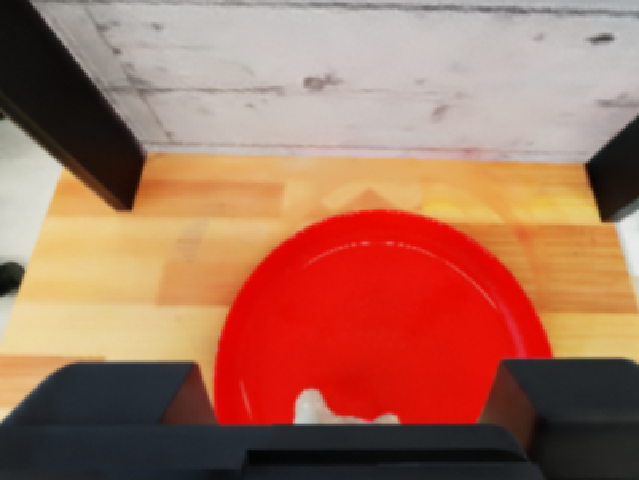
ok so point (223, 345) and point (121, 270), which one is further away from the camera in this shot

Of point (223, 345) and point (121, 270), the one sitting further away is point (121, 270).

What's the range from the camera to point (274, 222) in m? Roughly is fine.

The distance between the lens and point (274, 222) is 0.26 m.

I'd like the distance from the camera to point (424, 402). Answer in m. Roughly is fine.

The camera sees point (424, 402) at a depth of 0.21 m.

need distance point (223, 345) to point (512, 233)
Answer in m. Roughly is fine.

The direct distance between point (223, 345) and point (512, 233) works out to 0.20 m.

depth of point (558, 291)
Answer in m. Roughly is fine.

In this image, the depth of point (558, 291) is roughly 0.23 m.

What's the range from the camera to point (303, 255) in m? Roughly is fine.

The depth of point (303, 255) is 0.24 m.

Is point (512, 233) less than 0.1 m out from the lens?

no

